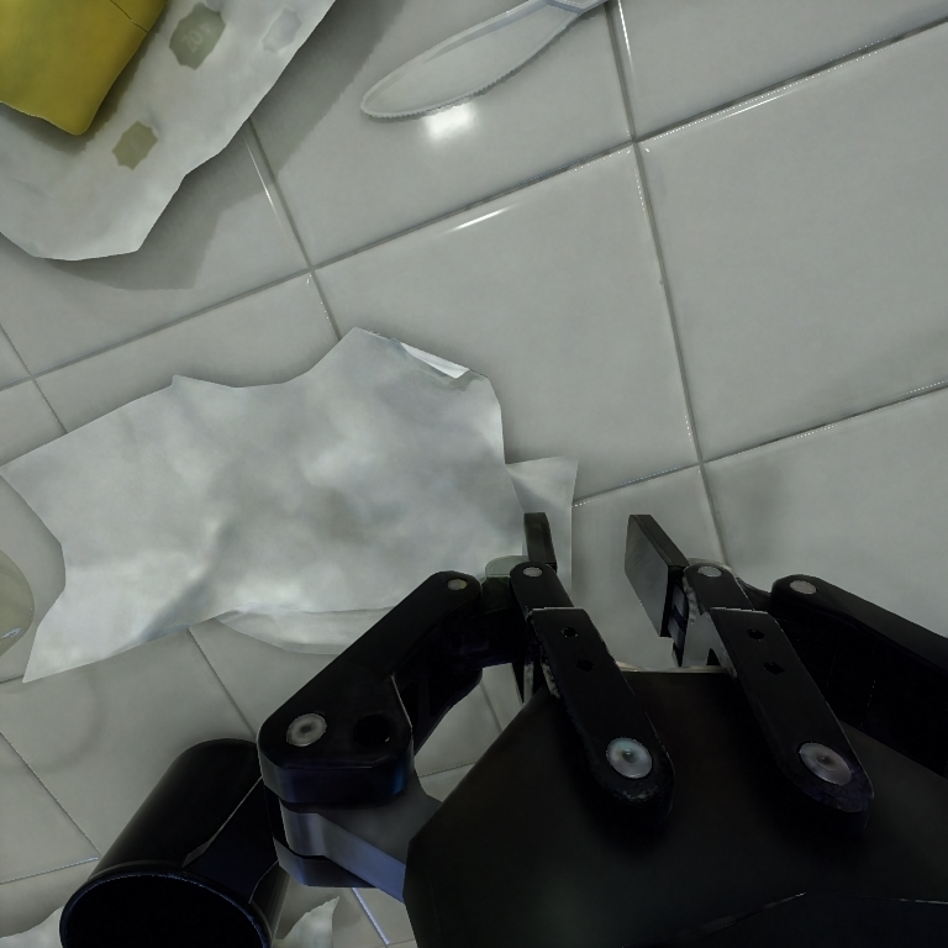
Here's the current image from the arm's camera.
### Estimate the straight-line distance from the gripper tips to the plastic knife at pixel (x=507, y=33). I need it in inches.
My estimate: 6.1 in.

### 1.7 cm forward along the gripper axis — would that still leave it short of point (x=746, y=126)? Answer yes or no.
yes

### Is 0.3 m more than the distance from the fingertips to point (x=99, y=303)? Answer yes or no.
yes

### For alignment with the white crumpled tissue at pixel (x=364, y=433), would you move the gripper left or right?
Hmm, left.

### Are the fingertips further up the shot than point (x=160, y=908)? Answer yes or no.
Yes.

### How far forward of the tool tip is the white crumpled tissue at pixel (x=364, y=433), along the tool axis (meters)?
0.018 m ahead.

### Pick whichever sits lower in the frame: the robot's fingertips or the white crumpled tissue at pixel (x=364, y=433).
In the frame, the robot's fingertips appear lower than the white crumpled tissue at pixel (x=364, y=433).

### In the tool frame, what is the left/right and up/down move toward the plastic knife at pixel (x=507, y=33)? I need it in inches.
You'd move 1.1 in left and 5.9 in up.

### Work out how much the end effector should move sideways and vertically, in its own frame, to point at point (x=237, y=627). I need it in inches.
You'd move 5.4 in left and 2.1 in down.

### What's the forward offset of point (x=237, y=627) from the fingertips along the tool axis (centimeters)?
Roughly 2.3 cm.

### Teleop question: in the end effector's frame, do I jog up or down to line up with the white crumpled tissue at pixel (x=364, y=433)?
Go up.

